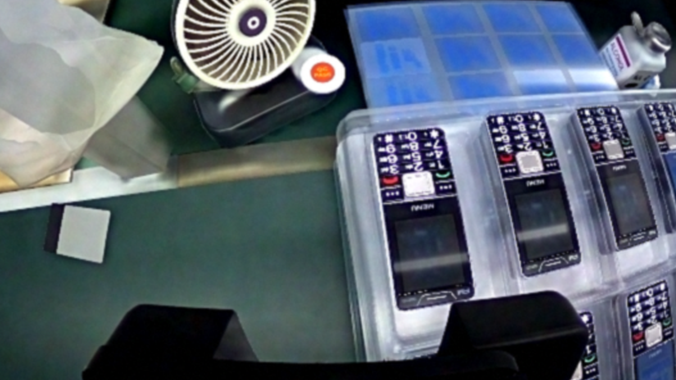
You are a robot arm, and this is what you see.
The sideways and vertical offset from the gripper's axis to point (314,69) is 1.4 inches to the left and 4.1 inches up.
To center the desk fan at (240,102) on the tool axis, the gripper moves 4.0 inches to the left and 3.1 inches up.
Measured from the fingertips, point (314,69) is 10.0 inches away.
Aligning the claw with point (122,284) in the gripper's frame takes 8.6 inches to the left and 2.9 inches down.
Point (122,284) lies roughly 10.6 inches from the fingertips.
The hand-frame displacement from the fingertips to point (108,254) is 9.5 inches to the left, 2.1 inches down and 6.1 inches forward.
